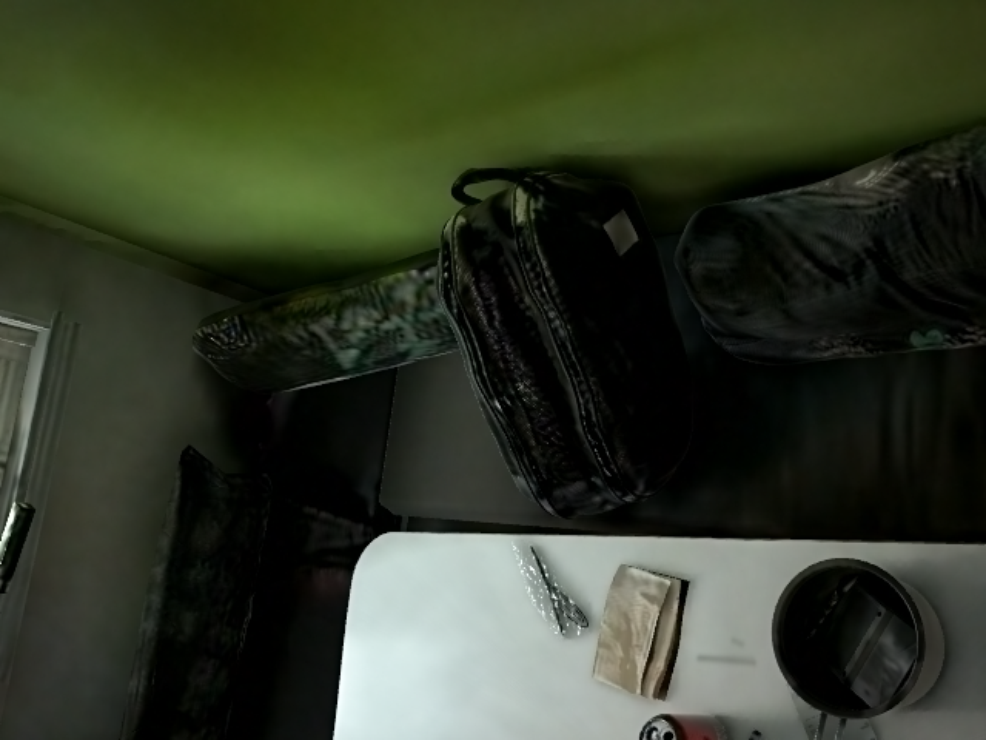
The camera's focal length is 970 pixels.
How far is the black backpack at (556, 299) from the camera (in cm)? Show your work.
Physical size ≈ 57.1 cm
Endpoints: (513, 169), (624, 502)
Size in the image = √((624 − 513)² + (502 − 169)²) = 351 px
Depth = focal length × physical size / size in the image = 970 × 57.1 / 351 = 157.8 cm
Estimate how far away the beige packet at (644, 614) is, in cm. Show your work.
Physical size ≈ 17.0 cm
Endpoints: (627, 691), (654, 572)
Size in the image = √((654 − 627)² + (691 − 572)²) = 122 px
Depth = focal length × physical size / size in the image = 970 × 17.0 / 122 = 135.2 cm
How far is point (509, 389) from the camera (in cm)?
156.1
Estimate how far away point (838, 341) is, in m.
1.48
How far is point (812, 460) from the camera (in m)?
1.50
